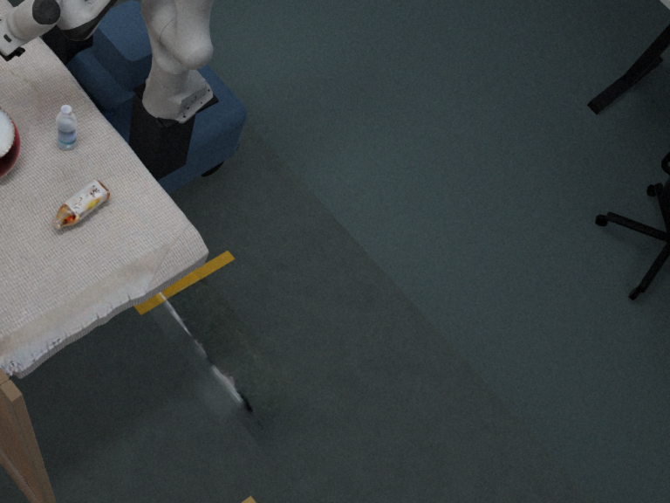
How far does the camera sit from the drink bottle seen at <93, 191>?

7.7 ft, roughly.

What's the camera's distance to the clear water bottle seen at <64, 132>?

Maybe 7.8 ft.

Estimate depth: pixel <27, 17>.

It's roughly 6.7 ft from the lens.

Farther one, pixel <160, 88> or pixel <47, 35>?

Pixel <47, 35>, it's more distant.

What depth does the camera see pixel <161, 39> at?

About 7.6 ft.

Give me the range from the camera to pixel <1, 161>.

Depth: 7.4 ft.

